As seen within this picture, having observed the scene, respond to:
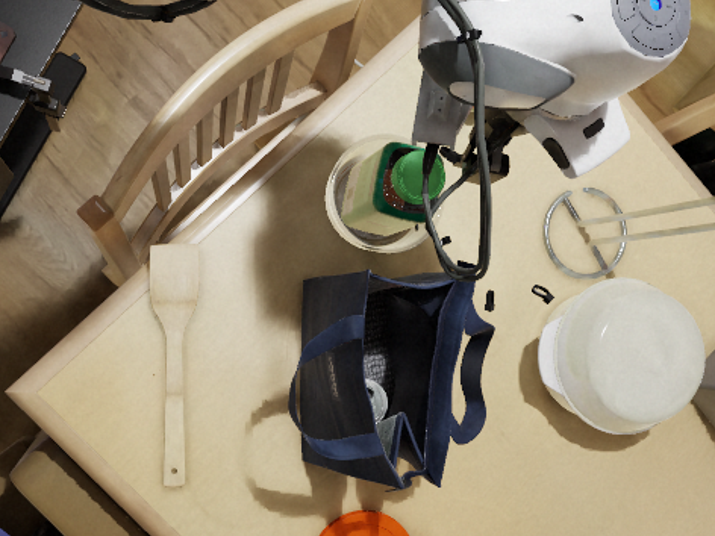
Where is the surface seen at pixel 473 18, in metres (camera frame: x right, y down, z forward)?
(0.078, -0.167, 0.570)

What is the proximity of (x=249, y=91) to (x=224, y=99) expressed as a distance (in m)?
0.065

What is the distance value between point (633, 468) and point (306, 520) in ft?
1.577

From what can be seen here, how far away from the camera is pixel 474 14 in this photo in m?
0.570

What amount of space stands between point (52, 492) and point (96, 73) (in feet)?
3.374

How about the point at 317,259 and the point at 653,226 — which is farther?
the point at 653,226

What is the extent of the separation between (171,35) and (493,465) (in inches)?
47.38

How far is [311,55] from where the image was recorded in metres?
1.939

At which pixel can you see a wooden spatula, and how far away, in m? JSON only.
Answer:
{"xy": [177, 309], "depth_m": 1.050}

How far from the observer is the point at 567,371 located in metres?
1.090

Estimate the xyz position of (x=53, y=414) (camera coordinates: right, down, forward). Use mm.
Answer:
(-366, 176, 1012)

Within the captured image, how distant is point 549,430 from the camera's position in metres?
1.186

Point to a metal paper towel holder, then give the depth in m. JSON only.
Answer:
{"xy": [696, 203], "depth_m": 0.963}

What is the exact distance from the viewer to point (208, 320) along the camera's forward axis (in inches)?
42.07

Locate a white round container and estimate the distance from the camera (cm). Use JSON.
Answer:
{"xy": [646, 361], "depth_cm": 106.6}

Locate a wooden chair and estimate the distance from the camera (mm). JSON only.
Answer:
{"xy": [338, 15], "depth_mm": 1070}

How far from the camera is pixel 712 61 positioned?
2.236 meters

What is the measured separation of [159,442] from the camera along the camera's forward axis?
1.043 m

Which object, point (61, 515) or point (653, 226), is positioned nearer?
point (61, 515)

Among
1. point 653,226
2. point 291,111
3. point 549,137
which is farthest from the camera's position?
point 291,111

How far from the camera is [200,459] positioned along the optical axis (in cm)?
105.6

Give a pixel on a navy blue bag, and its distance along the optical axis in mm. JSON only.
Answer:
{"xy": [376, 338], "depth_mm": 1123}
